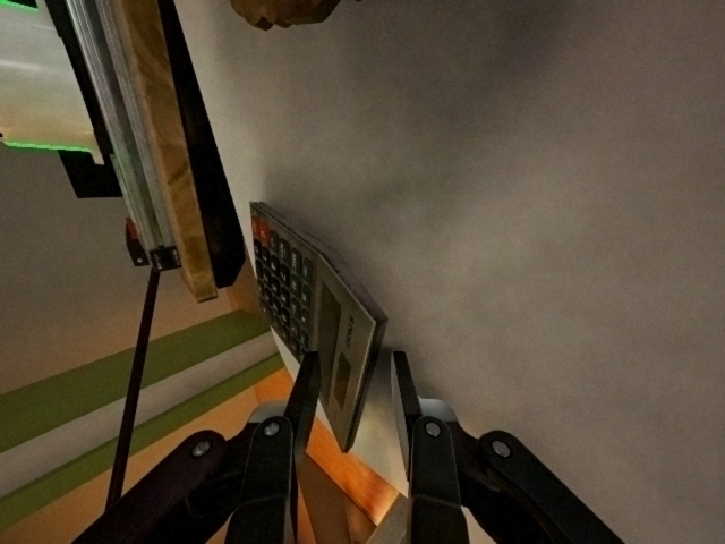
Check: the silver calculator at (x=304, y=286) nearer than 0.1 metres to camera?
No.
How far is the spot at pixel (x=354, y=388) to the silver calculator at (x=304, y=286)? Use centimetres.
6.1 centimetres.
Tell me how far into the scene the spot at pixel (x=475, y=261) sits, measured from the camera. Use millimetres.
84 millimetres.
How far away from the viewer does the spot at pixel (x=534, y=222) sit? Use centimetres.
6.9 centimetres.
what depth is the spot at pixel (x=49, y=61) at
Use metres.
0.275 metres.
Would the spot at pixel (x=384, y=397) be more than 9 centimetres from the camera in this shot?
Yes.
